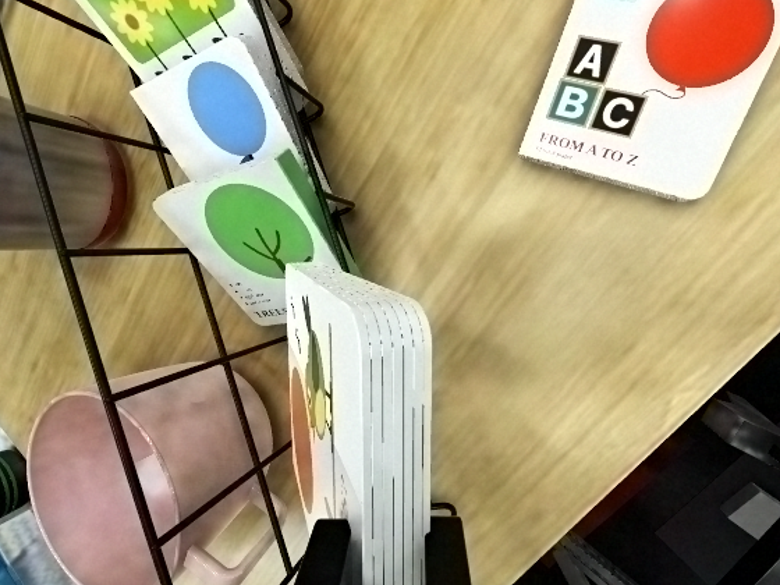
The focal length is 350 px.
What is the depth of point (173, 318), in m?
0.287
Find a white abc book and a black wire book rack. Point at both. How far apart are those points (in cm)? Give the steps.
White abc book: pixel (680, 41), depth ≈ 15.9 cm
Black wire book rack: pixel (66, 256), depth ≈ 15.4 cm
Gap across the image ≈ 29.6 cm
Depth gap = 15.9 - 15.4 = 0.5 cm
Straight-line distance = sqrt(gap across the image^2 + depth gap^2) = sqrt(29.6^2 + 0.5^2) = 29.6 cm
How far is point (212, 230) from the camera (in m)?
0.191
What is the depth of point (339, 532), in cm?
6.2
